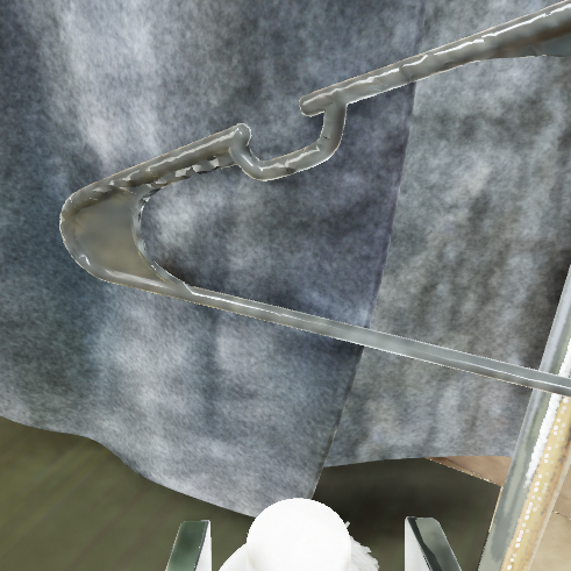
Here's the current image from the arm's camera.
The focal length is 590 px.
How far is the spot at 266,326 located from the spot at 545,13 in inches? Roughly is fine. Approximately 6 inches.
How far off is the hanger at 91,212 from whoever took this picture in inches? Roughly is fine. Approximately 10 inches.
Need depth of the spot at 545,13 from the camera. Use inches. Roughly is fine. Approximately 6 inches.
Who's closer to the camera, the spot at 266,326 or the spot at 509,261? The spot at 266,326.
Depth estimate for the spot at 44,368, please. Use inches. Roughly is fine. Approximately 15 inches.
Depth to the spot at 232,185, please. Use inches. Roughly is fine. Approximately 9 inches.
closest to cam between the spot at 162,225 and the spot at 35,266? The spot at 162,225.
